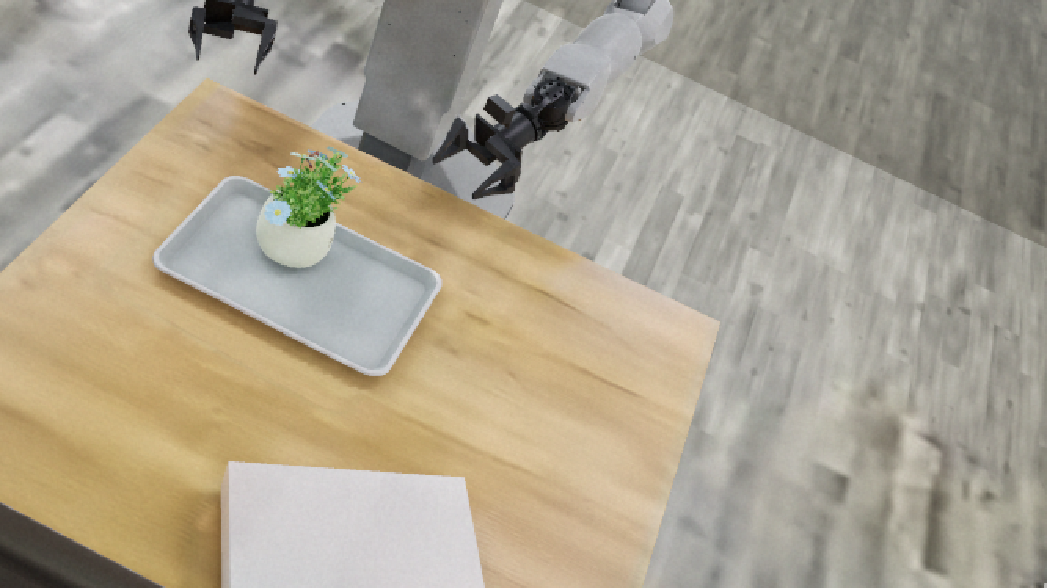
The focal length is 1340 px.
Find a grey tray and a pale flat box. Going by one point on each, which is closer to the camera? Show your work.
Grey tray: pixel (369, 326), depth ≈ 201.9 cm
Pale flat box: pixel (330, 549), depth ≈ 164.6 cm
Comparison: 164.6 < 201.9
Answer: pale flat box
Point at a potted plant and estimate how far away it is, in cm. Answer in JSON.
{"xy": [291, 220], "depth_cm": 199.2}
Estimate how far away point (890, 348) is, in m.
3.672
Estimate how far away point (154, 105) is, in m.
3.481
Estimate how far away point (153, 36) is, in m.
3.688
